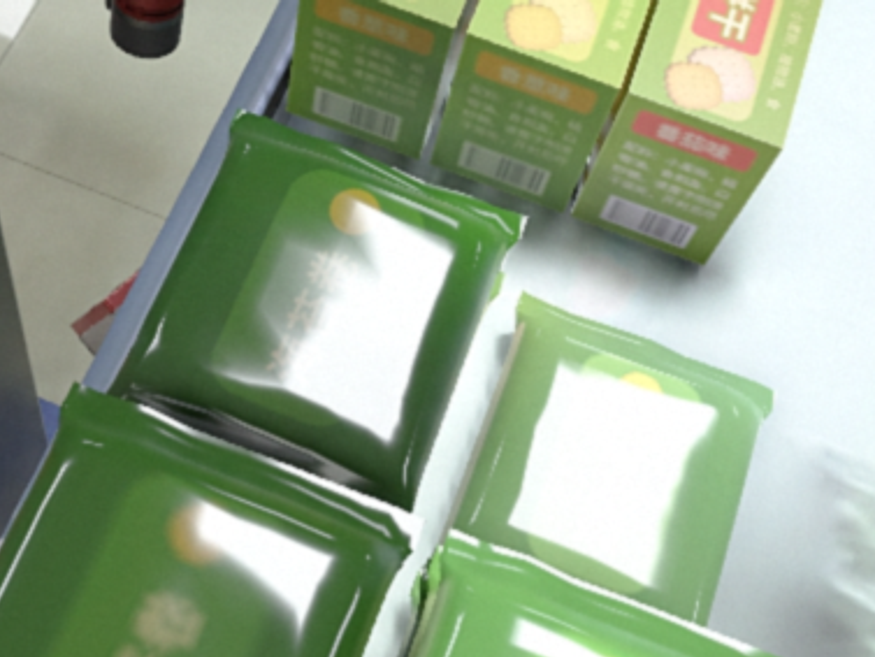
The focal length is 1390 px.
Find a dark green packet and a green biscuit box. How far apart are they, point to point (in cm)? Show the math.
Dark green packet: at (87, 588), depth: about 26.4 cm
Green biscuit box: at (525, 54), depth: about 38.3 cm
Difference in the image plane: about 16.4 cm
Depth difference = 38.3 - 26.4 = 11.9 cm
Straight-line distance = sqrt(difference in the image plane^2 + depth difference^2) = sqrt(16.4^2 + 11.9^2) = 20.3 cm
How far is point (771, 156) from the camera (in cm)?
38.4
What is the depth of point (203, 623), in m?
0.26
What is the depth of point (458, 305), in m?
0.33
